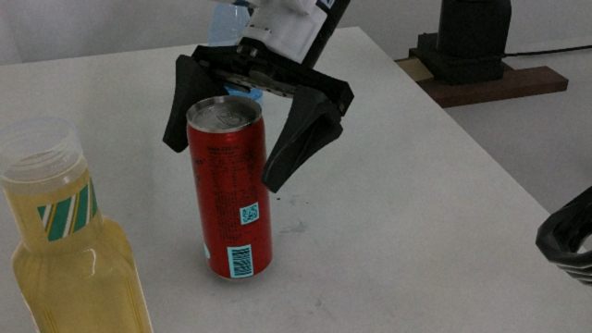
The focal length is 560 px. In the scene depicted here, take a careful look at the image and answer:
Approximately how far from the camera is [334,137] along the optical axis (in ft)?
1.37

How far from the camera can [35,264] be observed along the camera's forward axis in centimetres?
29.0

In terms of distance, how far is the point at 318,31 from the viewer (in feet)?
1.42

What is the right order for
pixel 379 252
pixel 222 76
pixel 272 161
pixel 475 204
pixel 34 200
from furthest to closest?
pixel 475 204
pixel 379 252
pixel 222 76
pixel 272 161
pixel 34 200

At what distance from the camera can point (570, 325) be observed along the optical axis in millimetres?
421

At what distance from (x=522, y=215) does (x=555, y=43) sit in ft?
1.97

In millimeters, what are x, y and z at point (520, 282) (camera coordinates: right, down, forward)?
(184, 95, 460)

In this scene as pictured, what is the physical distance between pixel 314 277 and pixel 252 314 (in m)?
0.06

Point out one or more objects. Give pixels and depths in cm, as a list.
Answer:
- yellow juice bottle (92,275): 29.3 cm
- red soda can (248,252): 44.6 cm

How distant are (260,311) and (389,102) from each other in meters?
0.39

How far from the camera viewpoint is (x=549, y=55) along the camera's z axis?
96.2 cm

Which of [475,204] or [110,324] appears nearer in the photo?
[110,324]

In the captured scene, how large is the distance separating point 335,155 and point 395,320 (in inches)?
9.57

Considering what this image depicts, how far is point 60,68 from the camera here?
2.853ft

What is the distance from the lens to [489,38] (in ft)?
2.63

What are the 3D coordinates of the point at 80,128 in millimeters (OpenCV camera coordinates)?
(-272, -48, 706)

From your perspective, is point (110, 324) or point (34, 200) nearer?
point (34, 200)

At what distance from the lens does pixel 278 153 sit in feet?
1.27
